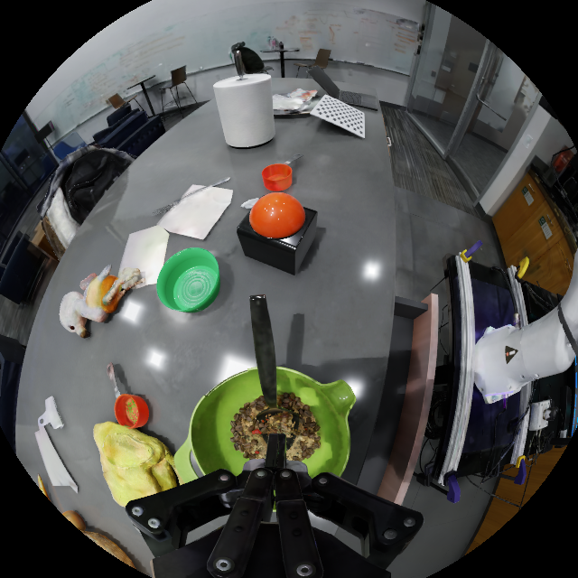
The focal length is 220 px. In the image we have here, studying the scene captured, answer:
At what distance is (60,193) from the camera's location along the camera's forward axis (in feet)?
1.50

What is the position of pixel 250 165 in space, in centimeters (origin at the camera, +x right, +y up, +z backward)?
(-10.6, 34.1, -53.8)

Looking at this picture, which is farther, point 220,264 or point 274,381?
point 220,264

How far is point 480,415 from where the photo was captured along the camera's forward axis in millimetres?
305

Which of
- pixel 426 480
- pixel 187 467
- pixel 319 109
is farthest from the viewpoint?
pixel 319 109

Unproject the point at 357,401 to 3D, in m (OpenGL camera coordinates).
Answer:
(0.104, -0.171, -0.295)

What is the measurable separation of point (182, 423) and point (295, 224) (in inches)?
14.31

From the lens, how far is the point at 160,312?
1.199ft

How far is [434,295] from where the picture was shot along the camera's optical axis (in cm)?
40.9

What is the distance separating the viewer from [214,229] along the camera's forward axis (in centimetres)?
44.1

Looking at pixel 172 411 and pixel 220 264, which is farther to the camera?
pixel 220 264

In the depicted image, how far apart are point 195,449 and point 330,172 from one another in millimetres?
627

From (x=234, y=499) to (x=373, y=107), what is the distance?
1270mm

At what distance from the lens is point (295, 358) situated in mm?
328

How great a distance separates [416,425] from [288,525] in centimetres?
39.1

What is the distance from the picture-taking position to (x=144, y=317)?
361 millimetres

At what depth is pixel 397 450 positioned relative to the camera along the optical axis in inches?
12.97
